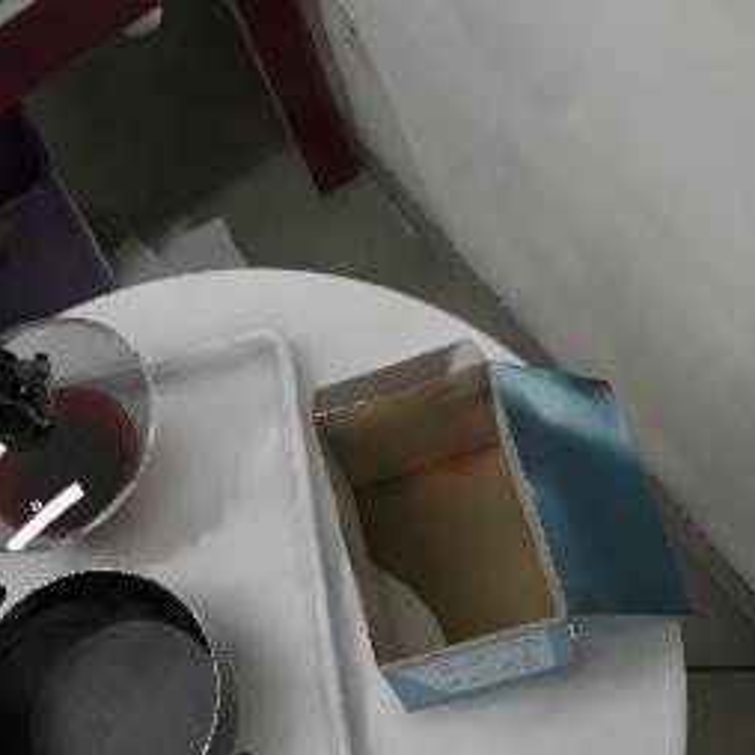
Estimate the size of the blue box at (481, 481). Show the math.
Physical span ≈ 30.0 cm
Edges: (436, 348), (547, 674)
Span in the image = √((547 − 436)² + (674 − 348)²) = 344 px
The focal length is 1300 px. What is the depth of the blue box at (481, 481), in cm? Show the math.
Depth = focal length × physical span / span in the image = 1300 × 30.0 / 344 = 113.4 cm
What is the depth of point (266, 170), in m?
2.377
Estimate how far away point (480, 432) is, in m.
1.214
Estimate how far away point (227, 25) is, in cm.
253.0
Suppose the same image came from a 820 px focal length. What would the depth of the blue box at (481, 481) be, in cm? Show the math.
Depth = focal length × physical span / span in the image = 820 × 30.0 / 344 = 71.5 cm
